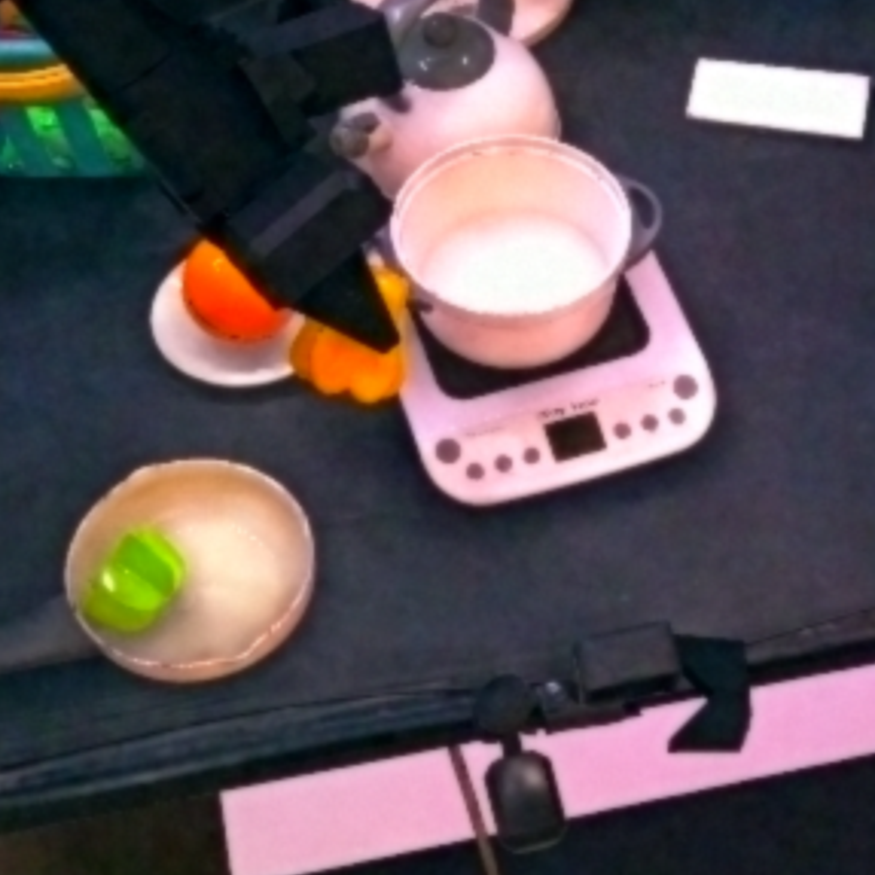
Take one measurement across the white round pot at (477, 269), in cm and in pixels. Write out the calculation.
Physical size ≈ 12.2 cm
Opposite edges: (410, 176), (609, 309)
Apparent size = √((609 − 410)² + (309 − 176)²) = 239 px
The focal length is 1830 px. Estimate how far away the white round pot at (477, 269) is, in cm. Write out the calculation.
Depth = focal length × physical size ÷ apparent size = 1830 × 12.2 ÷ 239 = 93.4 cm
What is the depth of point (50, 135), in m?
1.012
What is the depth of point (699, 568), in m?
0.917
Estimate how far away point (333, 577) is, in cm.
90.8
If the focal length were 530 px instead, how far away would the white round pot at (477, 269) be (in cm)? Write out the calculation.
Depth = focal length × physical size ÷ apparent size = 530 × 12.2 ÷ 239 = 27.1 cm
